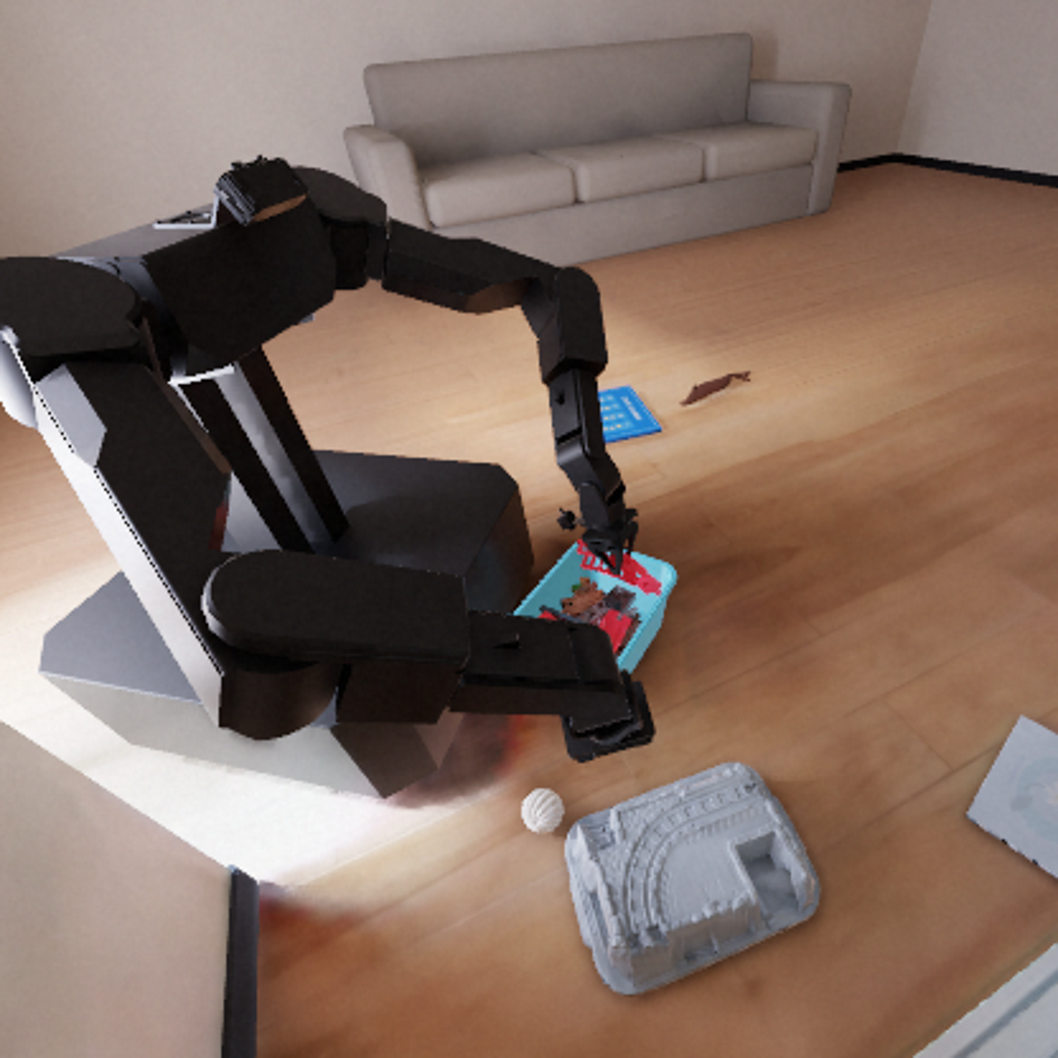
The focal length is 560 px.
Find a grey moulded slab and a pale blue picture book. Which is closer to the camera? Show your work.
Grey moulded slab: at (649, 909), depth ≈ 69.8 cm
Pale blue picture book: at (1056, 830), depth ≈ 79.7 cm
Compare the depths: 69.8 < 79.7
Answer: grey moulded slab
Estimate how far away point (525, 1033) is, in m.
0.677
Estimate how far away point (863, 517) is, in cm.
133.0
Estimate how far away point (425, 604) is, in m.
0.414
